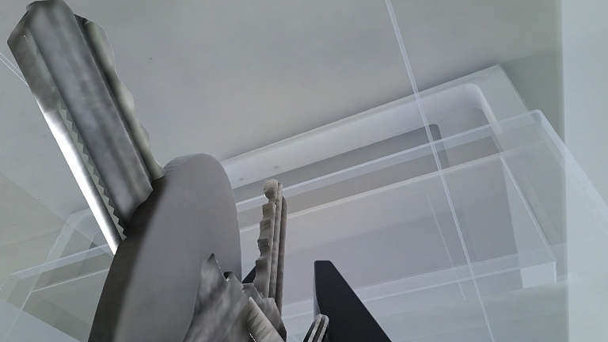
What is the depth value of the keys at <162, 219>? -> 36 millimetres
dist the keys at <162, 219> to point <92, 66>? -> 14 millimetres
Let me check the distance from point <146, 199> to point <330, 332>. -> 46 millimetres
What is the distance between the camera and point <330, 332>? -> 71 millimetres
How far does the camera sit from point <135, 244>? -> 33 millimetres
